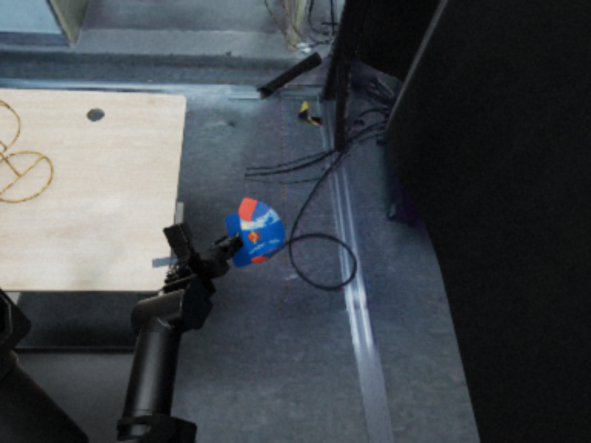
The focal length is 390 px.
- Under 0.71 m from the camera, pixel (83, 97)? (yes/no)
= No
- From this vantage point, how far off is pixel (85, 426) in m? Leave out the unit.
= 1.021
- How far away does pixel (434, 116) sit from the point where this was shot in m? Leave out the unit.
= 1.501
- Which one's nearer, pixel (122, 359) or pixel (436, 77)?
= pixel (122, 359)
- Can you tell how far pixel (85, 428) is from the camera in m? Leave out the unit.
= 1.020
- Checking: how far is pixel (59, 374) from my camera right now in m? Leave out the unit.
= 1.069
- Please determine how far apart pixel (434, 116) and pixel (85, 428) are. (Unit: m) Leave out the unit.
= 1.530
- Roughly how far is pixel (83, 97) from pixel (59, 374) in the actual scene in m? Leave out the unit.
= 0.804
